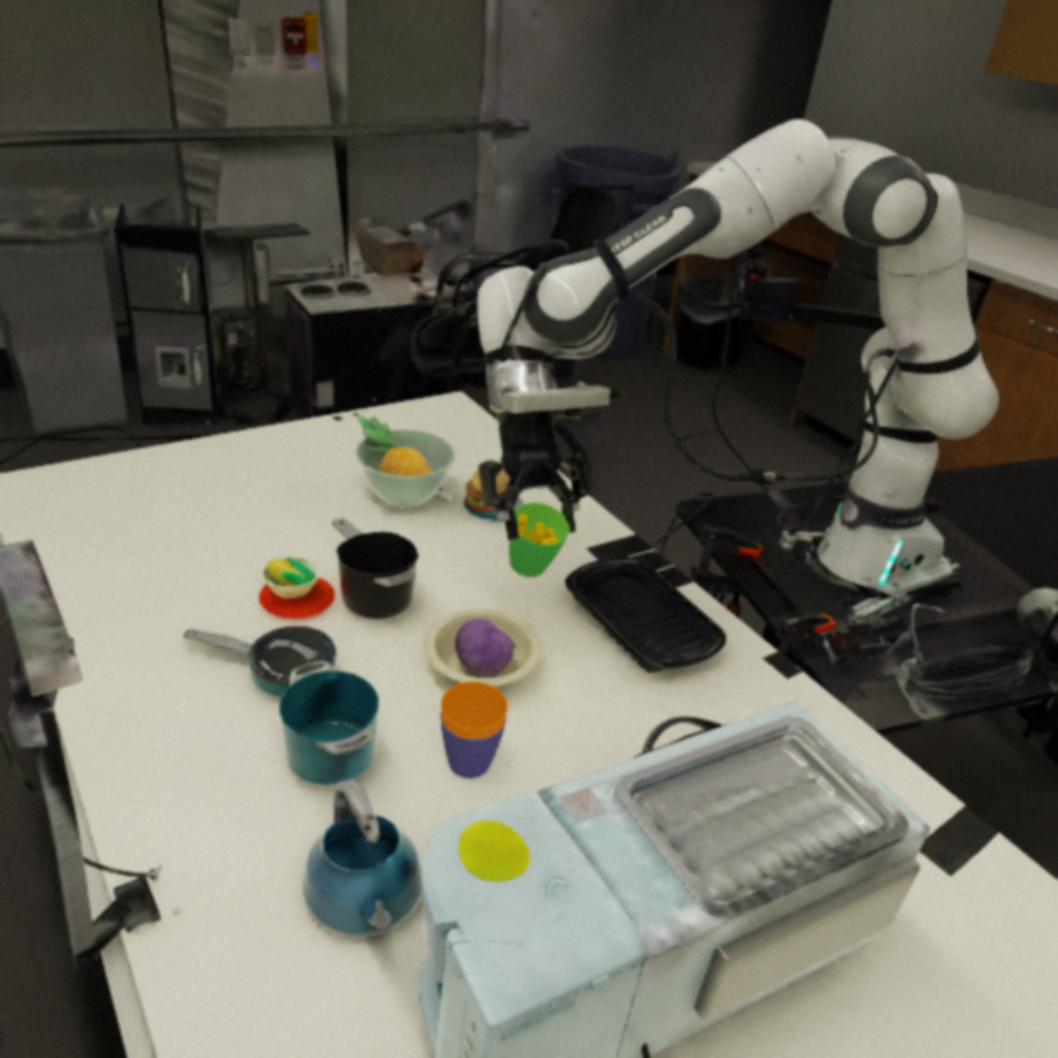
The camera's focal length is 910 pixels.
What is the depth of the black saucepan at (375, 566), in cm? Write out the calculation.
True size ≈ 10.9 cm
Opposite edges: (339, 571), (416, 562)
Size in the image = √((416 − 339)² + (571 − 562)²) = 78 px
Distance = focal length × true size ÷ size in the image = 910 × 10.9 ÷ 78 = 127.2 cm
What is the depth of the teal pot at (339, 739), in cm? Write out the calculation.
True size ≈ 14.4 cm
Opposite edges: (328, 663), (328, 785)
Size in the image = 785 − 663 = 122 px
Distance = focal length × true size ÷ size in the image = 910 × 14.4 ÷ 122 = 107.4 cm
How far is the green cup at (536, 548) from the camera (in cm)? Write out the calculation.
True size ≈ 9.8 cm
Opposite edges: (531, 576), (546, 504)
Size in the image = √((546 − 531)² + (576 − 504)²) = 74 px
Distance = focal length × true size ÷ size in the image = 910 × 9.8 ÷ 74 = 120.5 cm
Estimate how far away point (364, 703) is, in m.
1.108
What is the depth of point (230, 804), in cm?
102.2
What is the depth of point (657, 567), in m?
1.490
